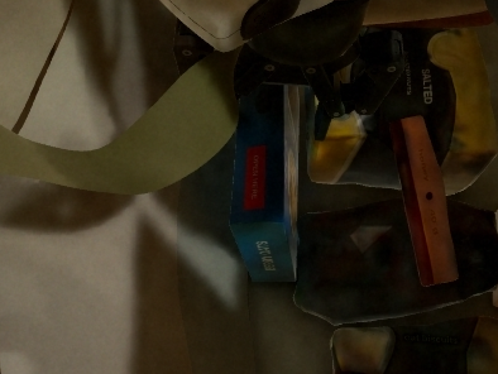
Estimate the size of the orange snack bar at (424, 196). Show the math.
Real size ≈ 13.1 cm
Edges: (409, 117), (441, 282)
Size in the image = √((441 − 409)² + (282 − 117)²) = 168 px
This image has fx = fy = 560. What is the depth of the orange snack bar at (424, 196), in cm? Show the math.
Depth = focal length × real size / size in the image = 560 × 13.1 / 168 = 43.7 cm
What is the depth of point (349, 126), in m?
0.437
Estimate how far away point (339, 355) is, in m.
0.410
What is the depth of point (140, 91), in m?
0.349
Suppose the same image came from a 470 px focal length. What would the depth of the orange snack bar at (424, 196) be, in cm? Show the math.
Depth = focal length × real size / size in the image = 470 × 13.1 / 168 = 36.6 cm
